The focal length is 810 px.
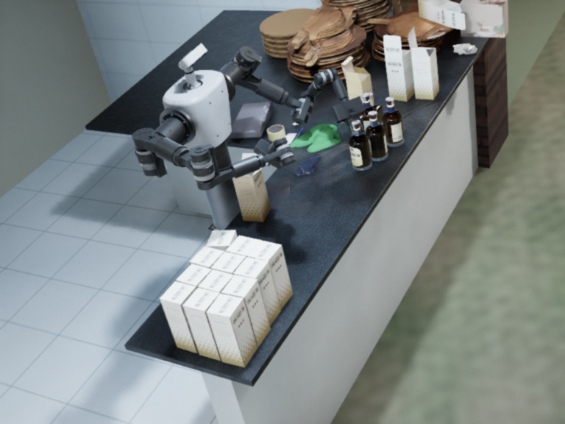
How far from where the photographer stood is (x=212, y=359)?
9.814 feet

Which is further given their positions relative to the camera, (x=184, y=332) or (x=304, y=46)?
(x=304, y=46)

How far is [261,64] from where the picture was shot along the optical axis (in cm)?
502.3

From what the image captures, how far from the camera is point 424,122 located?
409.0cm

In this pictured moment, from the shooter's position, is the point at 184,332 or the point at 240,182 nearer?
the point at 184,332

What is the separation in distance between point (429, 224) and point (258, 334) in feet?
6.656

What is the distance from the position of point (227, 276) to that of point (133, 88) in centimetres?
245.6

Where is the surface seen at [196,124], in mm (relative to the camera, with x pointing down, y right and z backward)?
(-379, -373, -3506)

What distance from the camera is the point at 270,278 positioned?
9.932 ft

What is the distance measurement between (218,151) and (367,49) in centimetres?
163.4

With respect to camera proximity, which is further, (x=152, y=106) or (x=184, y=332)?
(x=152, y=106)

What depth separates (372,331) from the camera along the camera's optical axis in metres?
4.208

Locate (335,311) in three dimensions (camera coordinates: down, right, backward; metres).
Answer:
(0.465, 0.245, -3.760)

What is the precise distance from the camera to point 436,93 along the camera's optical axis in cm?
429.7

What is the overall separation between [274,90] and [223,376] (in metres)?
1.593

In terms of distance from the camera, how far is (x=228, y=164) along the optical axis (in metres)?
3.759

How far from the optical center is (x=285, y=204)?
372.8cm
